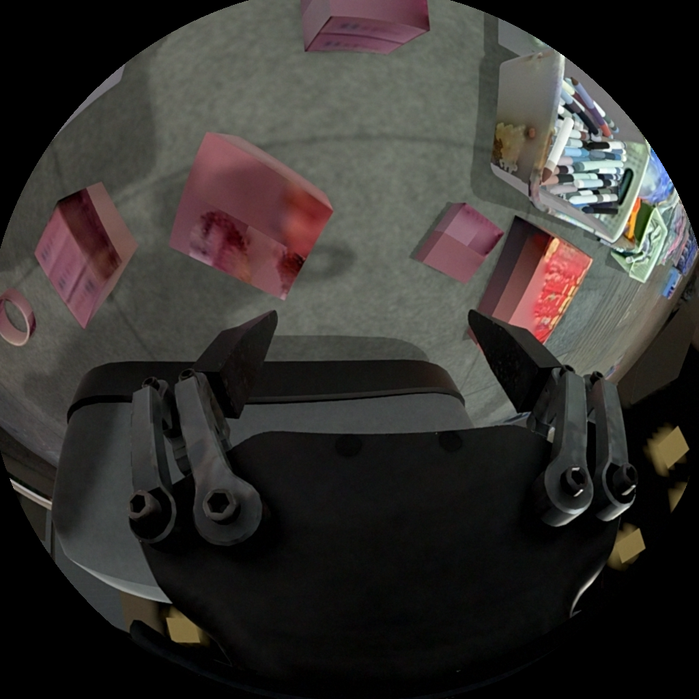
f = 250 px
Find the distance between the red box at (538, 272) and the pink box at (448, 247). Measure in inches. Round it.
5 inches.
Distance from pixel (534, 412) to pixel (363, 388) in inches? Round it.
7 inches.
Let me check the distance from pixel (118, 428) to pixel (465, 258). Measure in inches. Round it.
14 inches.
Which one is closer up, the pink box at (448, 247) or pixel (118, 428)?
Pixel (118, 428).
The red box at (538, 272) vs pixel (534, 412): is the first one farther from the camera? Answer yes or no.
Yes.
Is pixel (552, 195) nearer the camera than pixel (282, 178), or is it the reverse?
Pixel (282, 178).
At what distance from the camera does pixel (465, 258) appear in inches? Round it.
9 inches.
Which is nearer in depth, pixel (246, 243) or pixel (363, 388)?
Pixel (246, 243).
